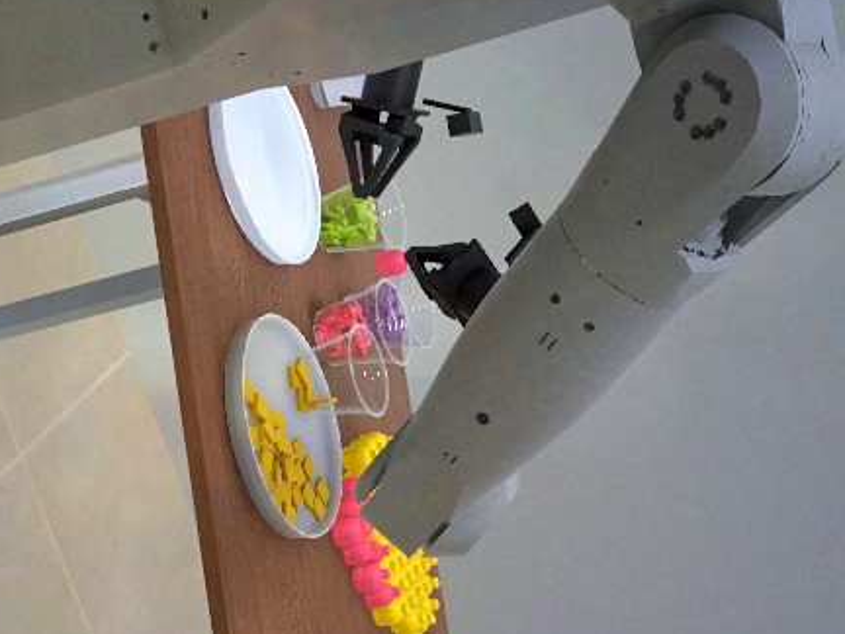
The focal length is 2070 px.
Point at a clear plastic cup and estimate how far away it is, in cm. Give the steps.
Position in the image: (353, 388)
Opposite edges: (336, 339), (336, 414)
Apparent span = 414 - 339 = 75 px
Real span ~ 7.8 cm
Distance = focal length * real span / apparent span = 2070 * 7.8 / 75 = 215.3 cm
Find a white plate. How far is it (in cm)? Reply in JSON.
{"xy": [284, 206], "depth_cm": 226.5}
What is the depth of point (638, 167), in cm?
138.4
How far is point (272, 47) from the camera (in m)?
1.490
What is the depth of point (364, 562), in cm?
223.5
